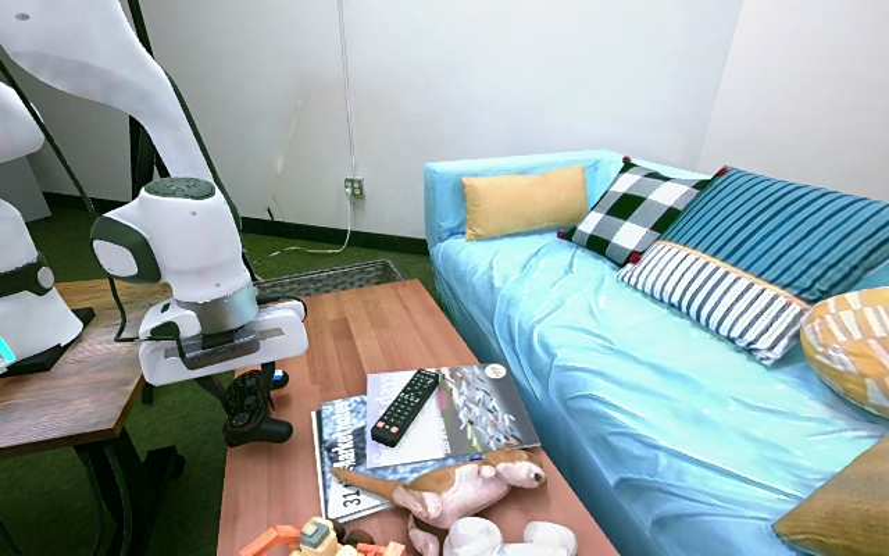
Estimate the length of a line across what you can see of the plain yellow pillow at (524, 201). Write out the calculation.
Physical span ≈ 19.9 cm
Edges: (522, 175), (527, 230)
Span in pixels = √((527 − 522)² + (230 − 175)²) = 55 px
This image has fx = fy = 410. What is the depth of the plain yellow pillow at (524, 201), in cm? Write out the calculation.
Depth = focal length × physical span / span in pixels = 410 × 19.9 / 55 = 148.3 cm
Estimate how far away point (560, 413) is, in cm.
84.9
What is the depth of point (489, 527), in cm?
45.8
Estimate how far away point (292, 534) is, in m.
0.45
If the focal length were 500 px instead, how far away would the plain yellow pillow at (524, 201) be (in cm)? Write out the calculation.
Depth = focal length × physical span / span in pixels = 500 × 19.9 / 55 = 180.9 cm
